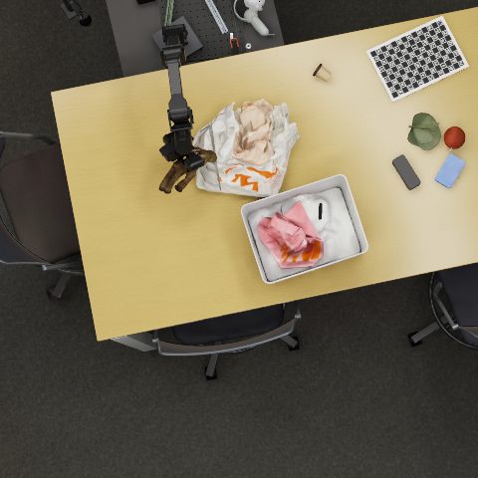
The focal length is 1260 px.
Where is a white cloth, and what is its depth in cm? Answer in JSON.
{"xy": [342, 242], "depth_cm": 447.4}
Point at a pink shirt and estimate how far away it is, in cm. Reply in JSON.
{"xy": [287, 243], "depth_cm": 441.5}
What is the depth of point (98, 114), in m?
4.56
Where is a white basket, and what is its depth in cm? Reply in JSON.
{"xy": [314, 188], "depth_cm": 444.5}
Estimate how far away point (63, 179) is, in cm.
475.1
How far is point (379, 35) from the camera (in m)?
4.61
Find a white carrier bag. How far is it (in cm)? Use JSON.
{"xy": [254, 184], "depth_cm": 448.3}
